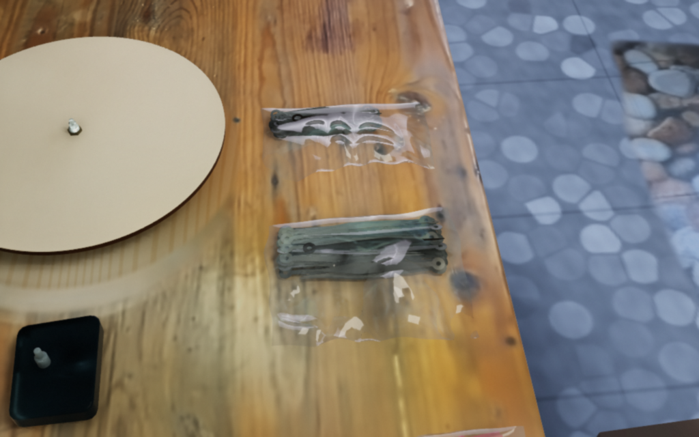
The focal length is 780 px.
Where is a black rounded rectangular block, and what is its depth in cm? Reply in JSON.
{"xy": [50, 356], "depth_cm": 44.8}
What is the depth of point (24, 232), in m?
0.493
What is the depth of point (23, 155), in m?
0.534
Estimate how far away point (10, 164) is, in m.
0.528
